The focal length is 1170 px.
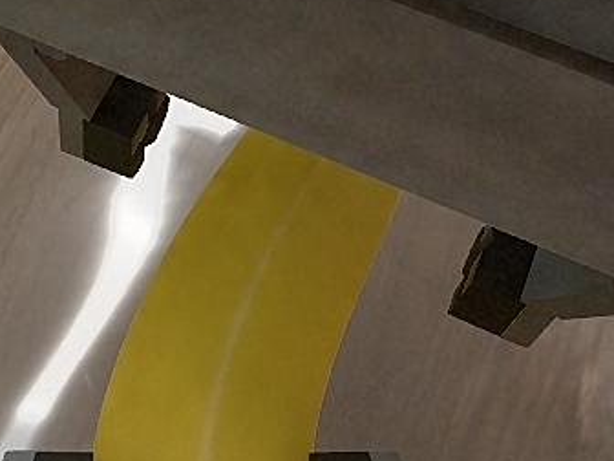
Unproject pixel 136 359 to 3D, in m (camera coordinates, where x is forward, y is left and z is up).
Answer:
(0.191, 0.028, -0.021)

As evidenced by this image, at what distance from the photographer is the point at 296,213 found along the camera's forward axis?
0.197 metres

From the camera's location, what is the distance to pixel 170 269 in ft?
0.650

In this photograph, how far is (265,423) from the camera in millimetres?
186

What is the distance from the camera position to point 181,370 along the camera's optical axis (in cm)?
18.6

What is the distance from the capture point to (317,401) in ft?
0.646

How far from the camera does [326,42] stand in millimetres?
144

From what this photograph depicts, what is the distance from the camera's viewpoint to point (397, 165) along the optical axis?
15.9 cm

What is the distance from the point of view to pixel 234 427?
18.2cm

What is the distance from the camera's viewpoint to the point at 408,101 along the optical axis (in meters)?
0.148
